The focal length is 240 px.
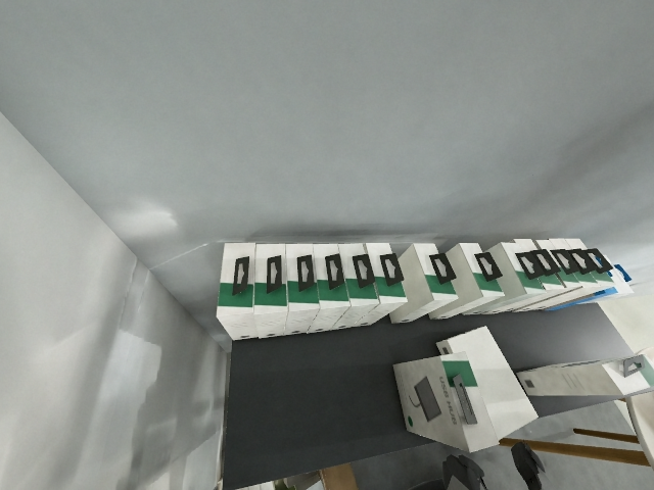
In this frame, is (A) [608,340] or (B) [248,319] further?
(A) [608,340]

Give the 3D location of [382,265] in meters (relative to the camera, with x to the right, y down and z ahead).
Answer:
(0.087, 0.037, 0.373)

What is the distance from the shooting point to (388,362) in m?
0.447

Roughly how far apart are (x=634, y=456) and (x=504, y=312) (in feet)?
2.807

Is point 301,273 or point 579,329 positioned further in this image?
point 579,329

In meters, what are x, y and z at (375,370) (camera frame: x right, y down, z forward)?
(0.089, 0.237, 0.436)

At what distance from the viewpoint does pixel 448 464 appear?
0.867 feet

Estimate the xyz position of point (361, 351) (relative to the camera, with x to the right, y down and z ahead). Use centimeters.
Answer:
(6.4, 20.9, 44.8)

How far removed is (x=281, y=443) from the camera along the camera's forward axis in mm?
355

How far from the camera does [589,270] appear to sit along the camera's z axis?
44.7 centimetres

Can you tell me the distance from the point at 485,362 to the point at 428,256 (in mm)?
235

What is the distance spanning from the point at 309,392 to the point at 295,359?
56 mm

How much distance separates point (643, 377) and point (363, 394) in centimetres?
42.2

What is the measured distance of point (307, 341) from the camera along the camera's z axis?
0.439 meters

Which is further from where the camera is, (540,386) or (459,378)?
(540,386)

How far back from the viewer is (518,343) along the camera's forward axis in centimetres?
52.0

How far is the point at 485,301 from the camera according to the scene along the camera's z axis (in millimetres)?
412

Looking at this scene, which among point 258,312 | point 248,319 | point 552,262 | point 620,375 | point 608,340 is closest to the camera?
point 258,312

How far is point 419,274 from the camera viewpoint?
39.2 cm

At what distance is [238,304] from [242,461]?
240mm

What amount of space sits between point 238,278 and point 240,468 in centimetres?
27.4

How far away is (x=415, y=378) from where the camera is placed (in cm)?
37.1

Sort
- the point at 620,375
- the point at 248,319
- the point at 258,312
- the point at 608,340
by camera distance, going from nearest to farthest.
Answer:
1. the point at 258,312
2. the point at 248,319
3. the point at 620,375
4. the point at 608,340
